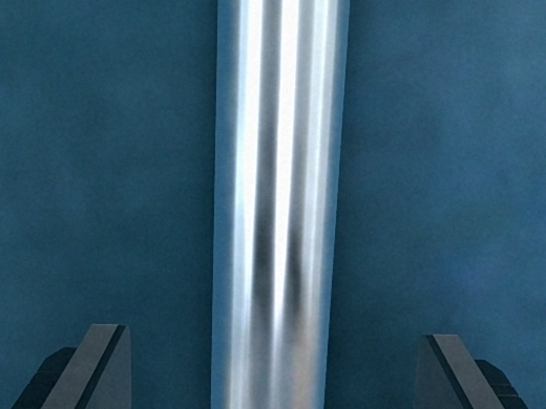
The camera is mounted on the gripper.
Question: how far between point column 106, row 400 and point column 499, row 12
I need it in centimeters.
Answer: Approx. 12.4 centimeters.

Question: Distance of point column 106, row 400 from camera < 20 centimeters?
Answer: Yes.

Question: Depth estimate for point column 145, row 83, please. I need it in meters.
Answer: Approx. 0.182 meters.

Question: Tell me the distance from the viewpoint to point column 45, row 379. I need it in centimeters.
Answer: Approx. 13.2 centimeters.

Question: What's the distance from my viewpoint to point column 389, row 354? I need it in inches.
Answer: Approx. 7.9 inches.

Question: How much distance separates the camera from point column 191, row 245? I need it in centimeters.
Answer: Approx. 19.2 centimeters.

